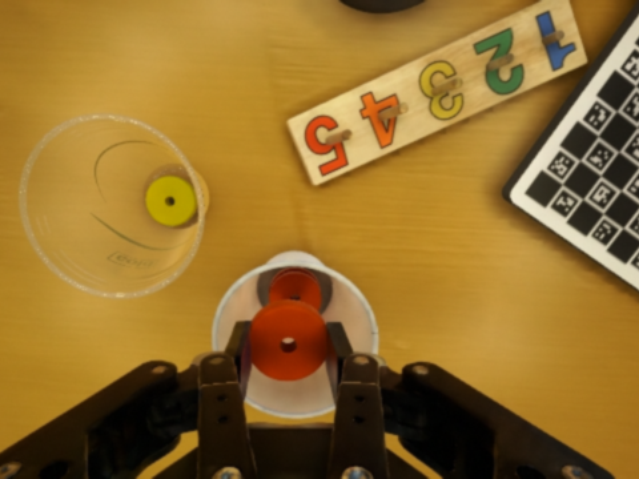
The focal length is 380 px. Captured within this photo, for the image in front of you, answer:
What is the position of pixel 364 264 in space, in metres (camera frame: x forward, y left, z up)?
(0.307, -0.034, -0.020)

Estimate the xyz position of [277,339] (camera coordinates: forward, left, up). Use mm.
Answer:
(167, 19, -45)

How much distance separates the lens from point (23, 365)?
0.985 ft

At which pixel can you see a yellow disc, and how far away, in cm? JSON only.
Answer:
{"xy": [180, 190], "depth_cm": 27.5}

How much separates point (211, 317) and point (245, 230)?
3.09 inches

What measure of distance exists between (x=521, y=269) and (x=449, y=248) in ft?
0.199

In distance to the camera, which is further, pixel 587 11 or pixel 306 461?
pixel 587 11

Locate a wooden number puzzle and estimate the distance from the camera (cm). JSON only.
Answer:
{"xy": [490, 60], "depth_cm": 28.0}

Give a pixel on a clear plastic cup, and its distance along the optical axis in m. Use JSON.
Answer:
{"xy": [131, 252], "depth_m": 0.235}

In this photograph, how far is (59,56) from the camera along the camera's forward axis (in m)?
0.266

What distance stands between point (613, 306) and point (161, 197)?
369 mm

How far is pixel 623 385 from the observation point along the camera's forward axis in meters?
0.339

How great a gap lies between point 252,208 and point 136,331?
0.471 ft

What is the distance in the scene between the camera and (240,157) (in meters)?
0.287

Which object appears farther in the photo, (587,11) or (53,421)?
(587,11)

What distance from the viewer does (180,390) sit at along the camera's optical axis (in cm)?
11.7

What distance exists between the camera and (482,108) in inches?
11.20

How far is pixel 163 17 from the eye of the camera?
26.8 centimetres

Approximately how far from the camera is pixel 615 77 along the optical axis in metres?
0.279

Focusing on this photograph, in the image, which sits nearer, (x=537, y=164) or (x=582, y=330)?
(x=537, y=164)

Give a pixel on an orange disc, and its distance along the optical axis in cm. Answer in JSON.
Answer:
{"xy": [308, 343], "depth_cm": 17.0}
